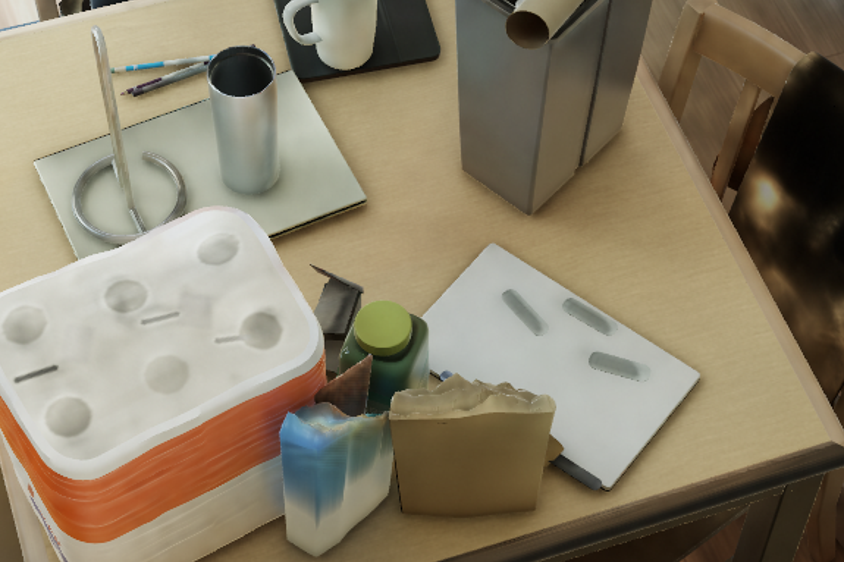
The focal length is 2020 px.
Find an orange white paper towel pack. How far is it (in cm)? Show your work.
Pixel: (188, 329)
Endpoints: (14, 468), (315, 318)
Size in the image = √((315 - 14)² + (468 - 318)²) = 336 px
True size ≈ 35.0 cm
Distance = focal length × true size / size in the image = 2020 × 35.0 / 336 = 210.4 cm
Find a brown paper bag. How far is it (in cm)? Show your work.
Pixel: (508, 443)
Endpoints: (393, 452), (553, 436)
Size in the image = √((553 - 393)² + (452 - 436)²) = 161 px
True size ≈ 16.5 cm
Distance = focal length × true size / size in the image = 2020 × 16.5 / 161 = 207.0 cm
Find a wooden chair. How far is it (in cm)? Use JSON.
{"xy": [728, 41], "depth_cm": 252.3}
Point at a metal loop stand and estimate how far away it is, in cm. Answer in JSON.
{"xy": [121, 175], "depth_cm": 241.3}
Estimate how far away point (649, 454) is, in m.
2.252
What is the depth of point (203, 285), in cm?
203.6
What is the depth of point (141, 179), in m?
2.455
